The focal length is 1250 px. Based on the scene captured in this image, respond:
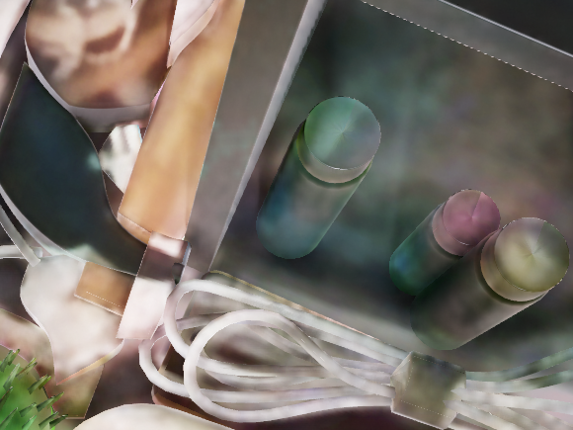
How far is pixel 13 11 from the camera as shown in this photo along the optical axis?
0.573 meters

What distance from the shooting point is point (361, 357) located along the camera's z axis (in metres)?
0.586

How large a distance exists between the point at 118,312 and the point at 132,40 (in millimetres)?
133

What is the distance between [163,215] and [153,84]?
2.68 inches

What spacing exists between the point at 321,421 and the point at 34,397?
0.132 m

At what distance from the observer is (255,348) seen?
579mm

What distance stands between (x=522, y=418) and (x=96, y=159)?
229mm

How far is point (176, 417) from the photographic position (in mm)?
545

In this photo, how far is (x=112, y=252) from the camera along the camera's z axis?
57.6 cm

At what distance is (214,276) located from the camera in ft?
1.927

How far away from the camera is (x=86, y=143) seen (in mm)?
596

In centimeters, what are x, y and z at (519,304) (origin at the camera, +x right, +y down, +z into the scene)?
(9.4, 3.7, 52.0)

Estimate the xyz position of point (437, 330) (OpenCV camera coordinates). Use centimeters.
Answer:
(7.1, 5.5, 59.7)

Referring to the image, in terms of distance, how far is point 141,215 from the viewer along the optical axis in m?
0.579
